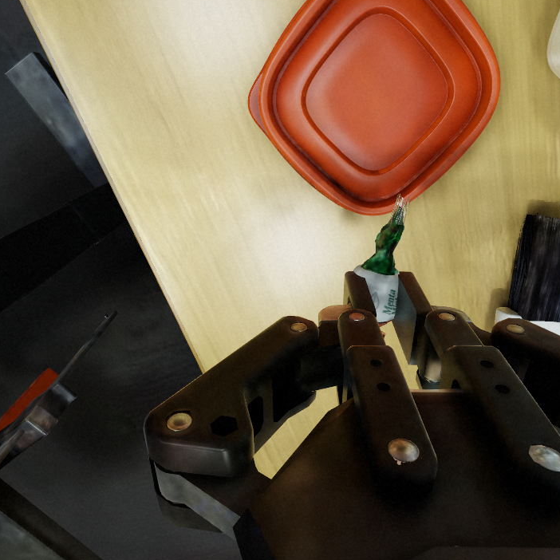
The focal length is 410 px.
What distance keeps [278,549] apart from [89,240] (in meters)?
0.715

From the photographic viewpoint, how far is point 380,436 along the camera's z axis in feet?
0.251

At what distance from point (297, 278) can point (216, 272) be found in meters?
0.053

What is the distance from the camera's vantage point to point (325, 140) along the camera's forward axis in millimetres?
227

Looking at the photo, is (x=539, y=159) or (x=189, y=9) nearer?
(x=189, y=9)

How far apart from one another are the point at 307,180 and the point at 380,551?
0.672 ft

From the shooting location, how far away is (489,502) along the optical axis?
71 millimetres

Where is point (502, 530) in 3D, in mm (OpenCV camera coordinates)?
(37, 42, 66)

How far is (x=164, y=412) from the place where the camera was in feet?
0.292

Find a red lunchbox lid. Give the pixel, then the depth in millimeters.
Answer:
(364,49), 211 millimeters

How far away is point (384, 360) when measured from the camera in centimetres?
9.9

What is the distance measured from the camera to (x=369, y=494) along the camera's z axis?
7.2 cm

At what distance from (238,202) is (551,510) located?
0.215 meters

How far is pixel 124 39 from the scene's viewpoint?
22.0 cm

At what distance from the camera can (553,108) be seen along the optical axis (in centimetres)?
22.5

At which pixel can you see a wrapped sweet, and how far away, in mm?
(384, 293), 160 mm

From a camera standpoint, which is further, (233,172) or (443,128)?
(233,172)

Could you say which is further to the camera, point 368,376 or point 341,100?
point 341,100

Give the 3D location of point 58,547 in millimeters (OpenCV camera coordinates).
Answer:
(-169, 205, 313)
